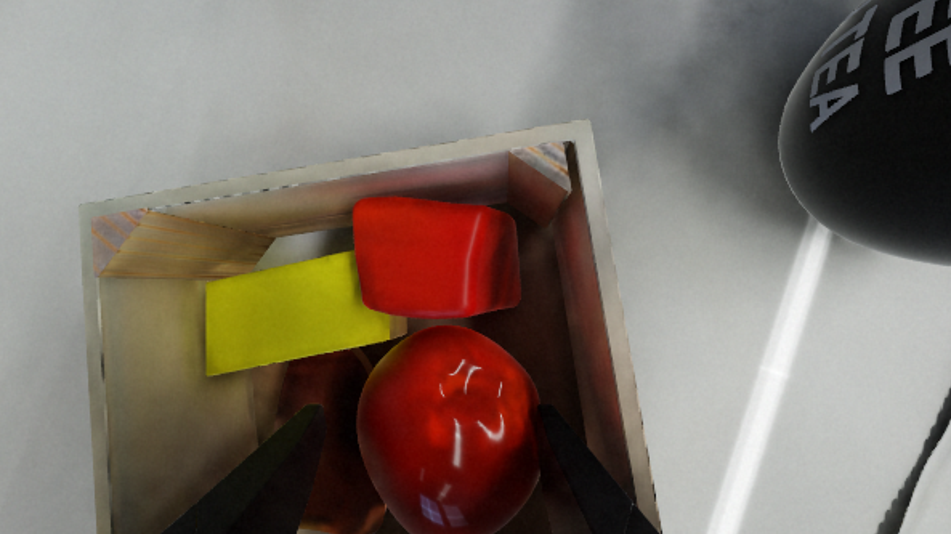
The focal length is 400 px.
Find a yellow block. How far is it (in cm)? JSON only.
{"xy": [315, 321], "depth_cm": 12.6}
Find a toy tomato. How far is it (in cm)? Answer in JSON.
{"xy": [456, 424], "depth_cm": 9.9}
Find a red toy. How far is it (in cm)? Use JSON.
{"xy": [461, 267], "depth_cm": 11.3}
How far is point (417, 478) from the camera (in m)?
0.098
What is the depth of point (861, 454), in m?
0.140
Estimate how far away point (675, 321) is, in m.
0.149
